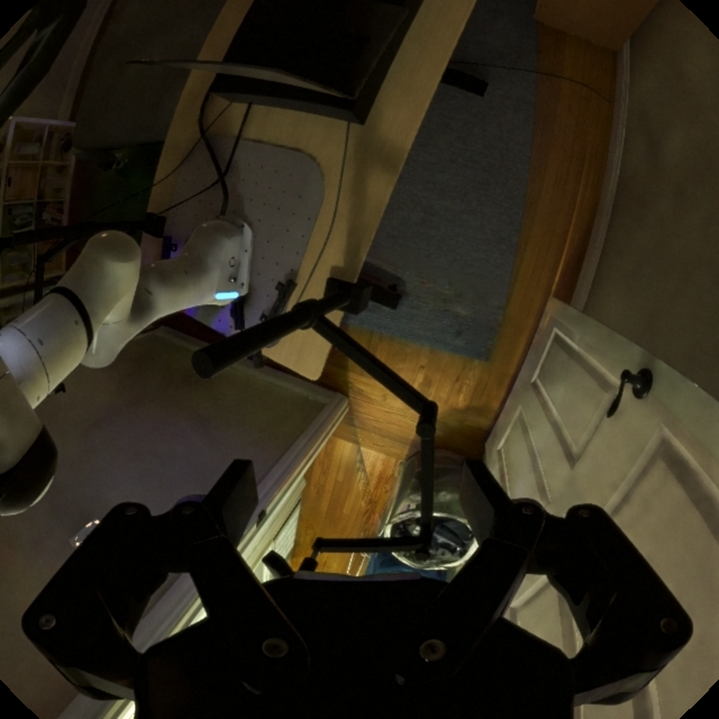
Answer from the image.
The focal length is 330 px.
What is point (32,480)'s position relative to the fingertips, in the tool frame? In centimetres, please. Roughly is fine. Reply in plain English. 28 centimeters left, 6 centimeters down and 2 centimeters forward to get there.
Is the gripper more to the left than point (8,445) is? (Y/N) N
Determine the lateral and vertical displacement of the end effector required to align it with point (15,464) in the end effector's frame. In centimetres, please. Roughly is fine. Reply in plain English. Translate 29 centimeters left and 4 centimeters down.
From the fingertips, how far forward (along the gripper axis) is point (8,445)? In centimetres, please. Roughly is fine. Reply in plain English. 1 centimeter or so.
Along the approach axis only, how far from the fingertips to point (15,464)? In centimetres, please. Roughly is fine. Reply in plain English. I'd say 1 centimeter.
